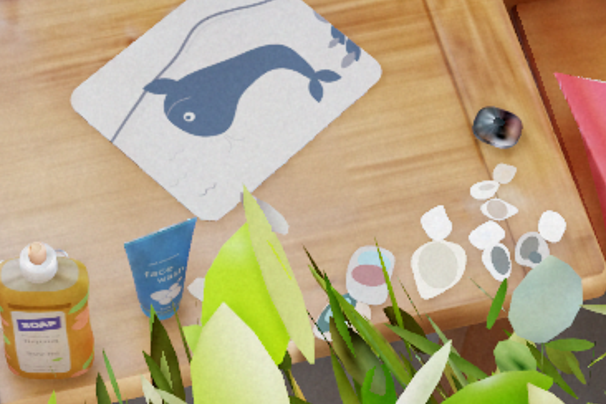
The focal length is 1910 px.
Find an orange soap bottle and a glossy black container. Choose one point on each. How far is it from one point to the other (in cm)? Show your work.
Orange soap bottle: pixel (28, 320), depth: about 167.6 cm
Glossy black container: pixel (497, 126), depth: about 195.0 cm
Gap in the image plane: about 46.3 cm
Depth gap = 195.0 - 167.6 = 27.4 cm
Straight-line distance = sqrt(gap in the image plane^2 + depth gap^2) = sqrt(46.3^2 + 27.4^2) = 53.8 cm
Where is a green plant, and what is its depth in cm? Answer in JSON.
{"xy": [227, 389], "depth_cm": 113.7}
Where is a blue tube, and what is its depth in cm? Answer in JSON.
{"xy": [166, 272], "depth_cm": 175.1}
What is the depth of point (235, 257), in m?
1.227
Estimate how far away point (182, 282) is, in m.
1.787
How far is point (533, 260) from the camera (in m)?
1.890
